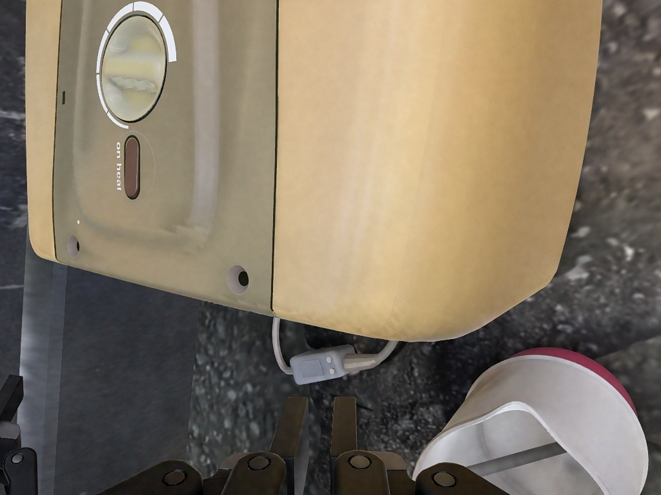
The additional distance from the camera to point (111,354), beyond the grey rod at (552,452), is 0.239 meters.
As the crow flies, the white cable at (339,356) to the grey rod at (552,452) is 0.243 meters.
Of the two, the white cable at (339,356) and point (341,202), the one nearest the camera is point (341,202).
The front-to-back separation from point (354,141) back to point (84,278) is 0.393 meters.
In camera coordinates, point (152,243) has a depth of 0.254 meters.
Out of point (466,262) and point (265,434), closest to the camera is point (466,262).
